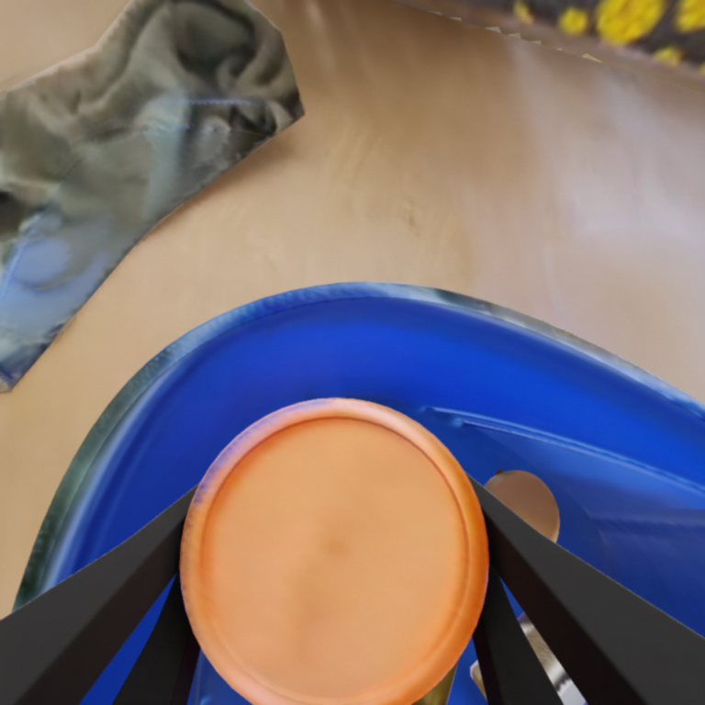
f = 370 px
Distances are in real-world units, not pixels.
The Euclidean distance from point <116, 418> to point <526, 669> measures 115 mm.
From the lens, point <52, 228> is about 238 mm away.
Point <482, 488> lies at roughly 89 mm from the camera.
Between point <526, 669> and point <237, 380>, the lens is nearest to point <526, 669>.
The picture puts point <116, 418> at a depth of 105 mm.
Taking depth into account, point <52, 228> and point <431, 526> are 286 mm apart.
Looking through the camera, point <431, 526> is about 75 mm away.
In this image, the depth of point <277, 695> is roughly 65 mm.
